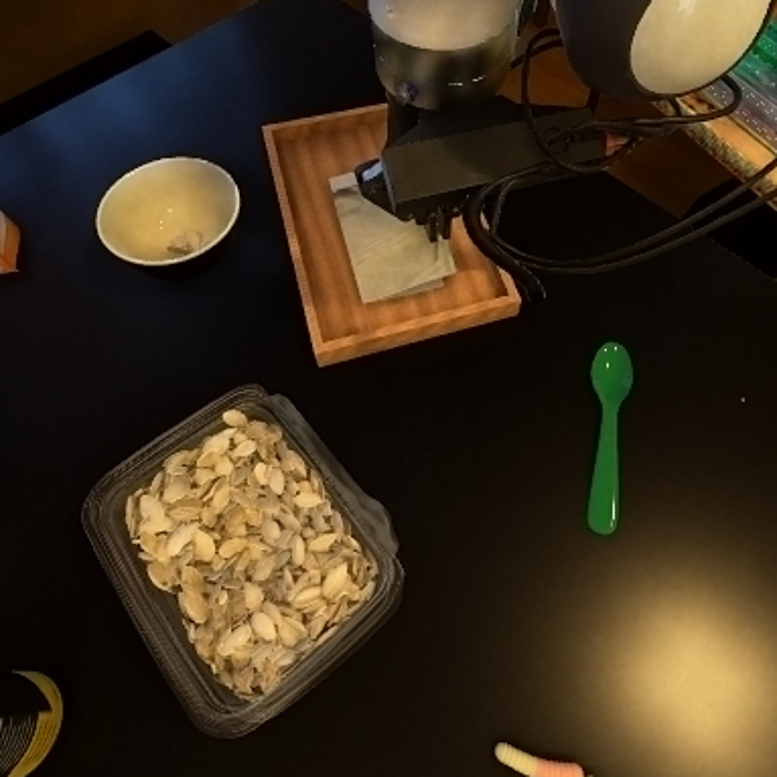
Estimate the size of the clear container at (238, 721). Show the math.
Physical size ≈ 18.3 cm
Edges: (162, 434), (326, 669)
Size in pixels = √((326 − 162)² + (669 − 434)²) = 287 px
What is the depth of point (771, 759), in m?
0.392
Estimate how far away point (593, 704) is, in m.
0.403
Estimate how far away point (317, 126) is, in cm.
64.5
